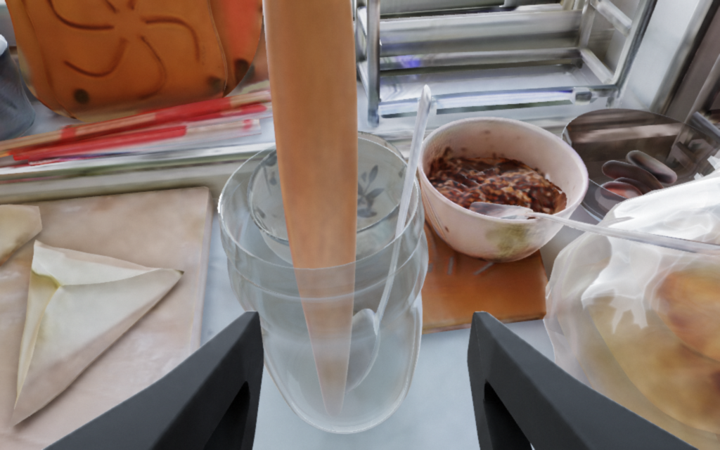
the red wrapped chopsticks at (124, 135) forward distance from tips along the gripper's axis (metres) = 0.305
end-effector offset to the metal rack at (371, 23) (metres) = 0.007 to the right, 0.023 up, 0.303 forward
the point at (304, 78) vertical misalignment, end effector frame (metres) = 0.033 up
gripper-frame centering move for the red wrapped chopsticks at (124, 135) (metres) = 0.192 to the left, 0.062 down
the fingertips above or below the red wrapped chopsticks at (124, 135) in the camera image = below
